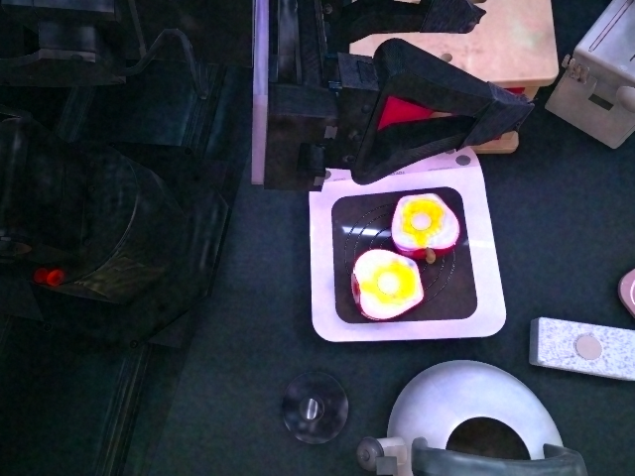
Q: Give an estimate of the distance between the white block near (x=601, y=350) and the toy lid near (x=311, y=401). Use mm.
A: 226 millimetres or so.
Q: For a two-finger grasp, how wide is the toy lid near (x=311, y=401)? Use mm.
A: I'd say 57 millimetres.
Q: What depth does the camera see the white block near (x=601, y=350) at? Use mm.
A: The camera is 308 millimetres from the white block near (x=601, y=350).
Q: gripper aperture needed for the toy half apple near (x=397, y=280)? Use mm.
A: Probably around 55 millimetres.
